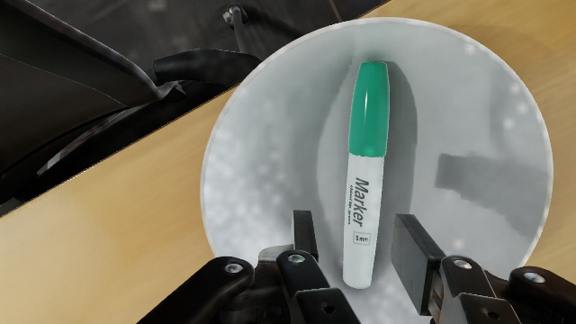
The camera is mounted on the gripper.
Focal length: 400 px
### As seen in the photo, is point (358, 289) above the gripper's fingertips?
No.

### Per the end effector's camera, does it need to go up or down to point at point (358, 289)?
Looks like down.

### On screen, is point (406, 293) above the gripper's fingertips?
No.

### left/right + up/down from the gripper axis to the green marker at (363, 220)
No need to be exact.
Move 2 cm to the right and 2 cm down.

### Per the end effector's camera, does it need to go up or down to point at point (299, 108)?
Looks like up.

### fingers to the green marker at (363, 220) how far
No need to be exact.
Close to 7 cm.

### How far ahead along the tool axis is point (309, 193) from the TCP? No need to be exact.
Estimated 10 cm.

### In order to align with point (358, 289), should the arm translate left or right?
Right, judging by the image.

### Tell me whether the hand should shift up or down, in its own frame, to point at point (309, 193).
In the end effector's frame, pointing straight at point (309, 193) requires the gripper to move down.

